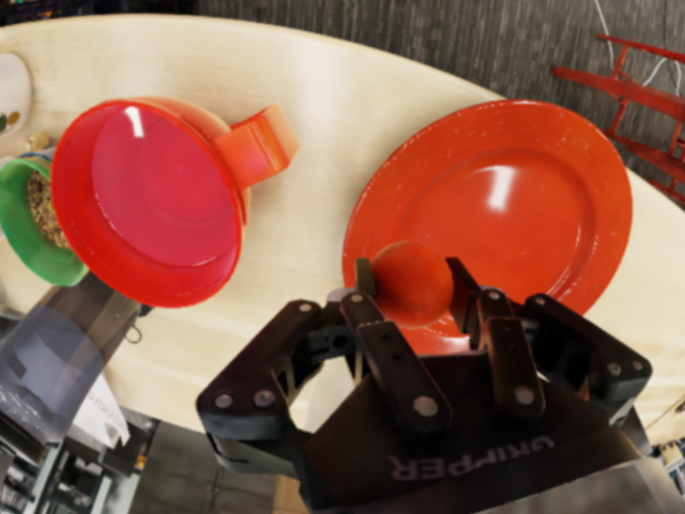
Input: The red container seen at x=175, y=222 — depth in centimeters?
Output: 21.7 cm
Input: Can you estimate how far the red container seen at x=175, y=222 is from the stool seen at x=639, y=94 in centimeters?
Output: 105.8 cm
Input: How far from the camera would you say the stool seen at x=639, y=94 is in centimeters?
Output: 58.3 cm
